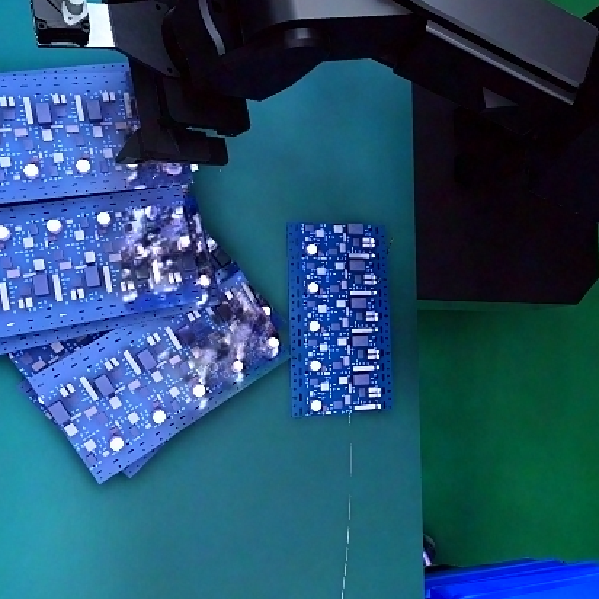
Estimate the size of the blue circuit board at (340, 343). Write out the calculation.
Physical size ≈ 18.8 cm
Edges: (337, 224), (342, 414)
Apparent size = √((342 - 337)² + (414 - 224)²) = 190 px
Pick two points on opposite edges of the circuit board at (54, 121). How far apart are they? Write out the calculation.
Physical size ≈ 10.4 cm
Edges: (50, 74), (63, 197)
Apparent size = √((63 - 50)² + (197 - 74)²) = 124 px
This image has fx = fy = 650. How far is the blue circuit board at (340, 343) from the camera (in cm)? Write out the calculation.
Distance = focal length × physical size / apparent size = 650 × 18.8 / 190 = 64.3 cm
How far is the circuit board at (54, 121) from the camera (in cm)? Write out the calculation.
Distance = focal length × physical size / apparent size = 650 × 10.4 / 124 = 54.5 cm
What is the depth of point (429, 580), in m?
0.83
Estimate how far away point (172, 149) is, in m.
0.41
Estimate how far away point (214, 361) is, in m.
0.58
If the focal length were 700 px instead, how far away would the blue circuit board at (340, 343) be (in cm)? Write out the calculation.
Distance = focal length × physical size / apparent size = 700 × 18.8 / 190 = 69.3 cm
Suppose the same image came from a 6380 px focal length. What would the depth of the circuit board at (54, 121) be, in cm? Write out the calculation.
Distance = focal length × physical size / apparent size = 6380 × 10.4 / 124 = 535.1 cm
